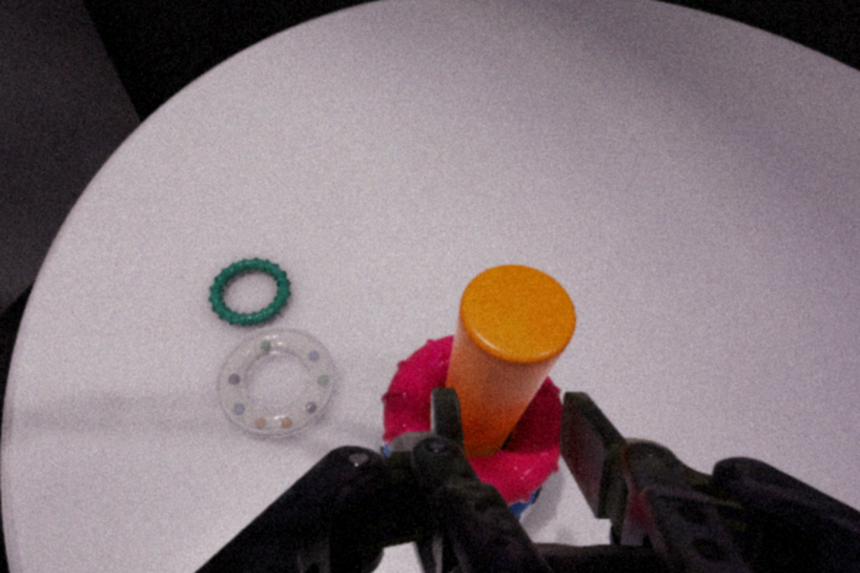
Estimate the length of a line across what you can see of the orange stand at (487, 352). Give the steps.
Real size ≈ 4.0 cm
Edges: (455, 331), (540, 386)
Size in the image = sqrt((540 - 455)^2 + (386 - 331)^2) = 101 px
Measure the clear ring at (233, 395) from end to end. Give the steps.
Real size ≈ 8.2 cm
Edges: (215, 381), (336, 381)
Size in the image = 336 - 215 = 121 px
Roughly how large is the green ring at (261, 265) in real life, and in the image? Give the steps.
Real size ≈ 6.1 cm
Edges: (211, 292), (290, 292)
Size in the image = 290 - 211 = 79 px
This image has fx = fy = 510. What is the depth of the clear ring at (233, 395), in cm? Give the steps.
Depth = focal length * real size / size in the image = 510 * 8.2 / 121 = 34.6 cm
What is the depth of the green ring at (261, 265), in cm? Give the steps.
Depth = focal length * real size / size in the image = 510 * 6.1 / 79 = 39.4 cm
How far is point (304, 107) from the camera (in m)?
0.528
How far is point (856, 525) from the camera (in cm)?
9.5
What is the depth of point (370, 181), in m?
0.475
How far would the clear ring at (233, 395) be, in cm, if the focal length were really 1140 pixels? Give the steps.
Depth = focal length * real size / size in the image = 1140 * 8.2 / 121 = 77.3 cm
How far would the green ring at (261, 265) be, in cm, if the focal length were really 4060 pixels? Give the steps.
Depth = focal length * real size / size in the image = 4060 * 6.1 / 79 = 313.5 cm
